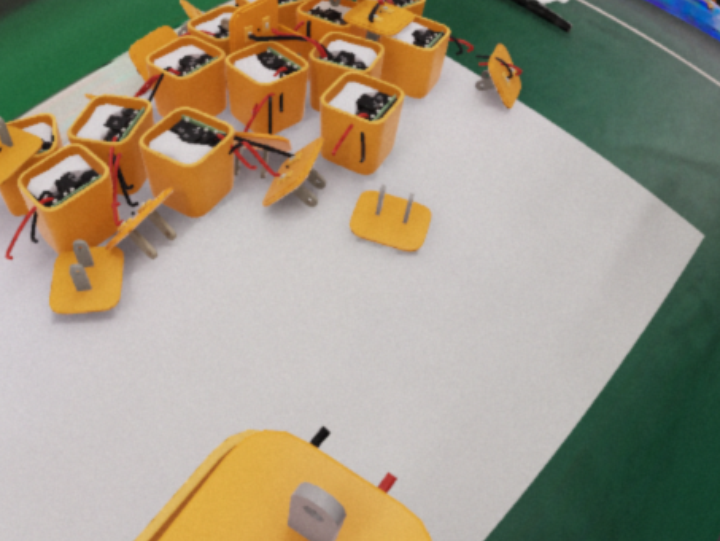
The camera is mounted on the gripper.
Which is at a greater distance from the camera, the spot at pixel (247, 88) or the spot at pixel (73, 188)?

The spot at pixel (247, 88).

How far into the scene is the spot at pixel (53, 32), counting from the camera?

Approx. 40 cm.

What depth would a depth sensor at the camera report for the orange plug adapter at (81, 182)?

Approx. 25 cm.

depth of the spot at pixel (566, 0)

Approx. 46 cm.

depth check: the spot at pixel (323, 478) beyond the spot at pixel (112, 204)?

No.

i need the depth for the spot at pixel (189, 67)

Approx. 30 cm.

